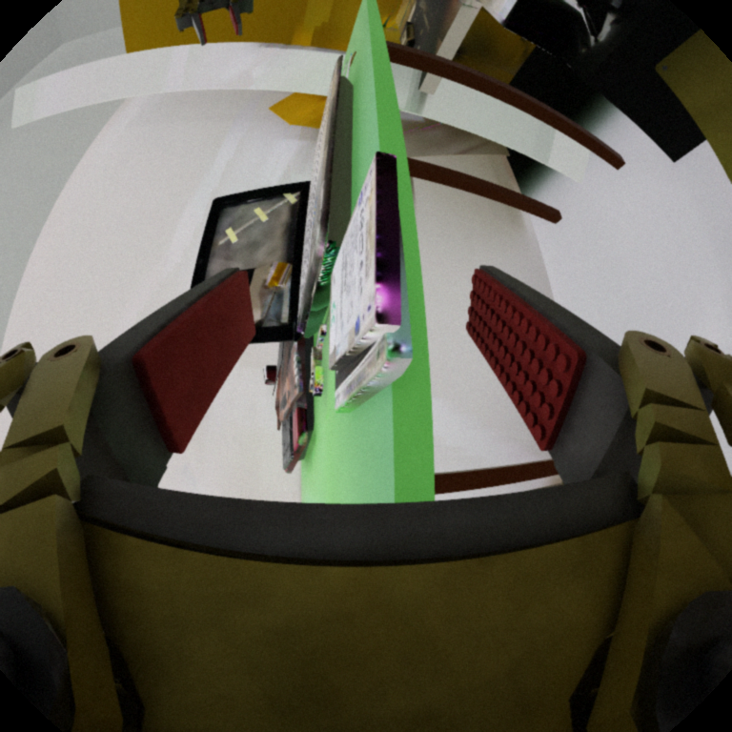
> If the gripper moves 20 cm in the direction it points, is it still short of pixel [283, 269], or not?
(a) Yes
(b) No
(a) Yes
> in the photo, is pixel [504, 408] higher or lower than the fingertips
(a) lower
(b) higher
(a) lower
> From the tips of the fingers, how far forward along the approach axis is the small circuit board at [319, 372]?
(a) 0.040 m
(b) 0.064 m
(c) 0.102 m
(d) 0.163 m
(d) 0.163 m
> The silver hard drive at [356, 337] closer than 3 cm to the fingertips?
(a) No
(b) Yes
(b) Yes
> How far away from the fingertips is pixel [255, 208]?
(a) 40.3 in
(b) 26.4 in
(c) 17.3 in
(c) 17.3 in
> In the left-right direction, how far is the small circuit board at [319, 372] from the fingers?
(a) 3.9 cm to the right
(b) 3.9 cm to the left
(b) 3.9 cm to the left
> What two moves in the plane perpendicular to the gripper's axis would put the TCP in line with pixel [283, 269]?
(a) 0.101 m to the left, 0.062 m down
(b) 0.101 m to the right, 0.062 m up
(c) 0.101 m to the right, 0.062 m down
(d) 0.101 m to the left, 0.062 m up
(a) 0.101 m to the left, 0.062 m down
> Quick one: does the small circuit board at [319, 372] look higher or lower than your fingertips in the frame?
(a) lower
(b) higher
(a) lower
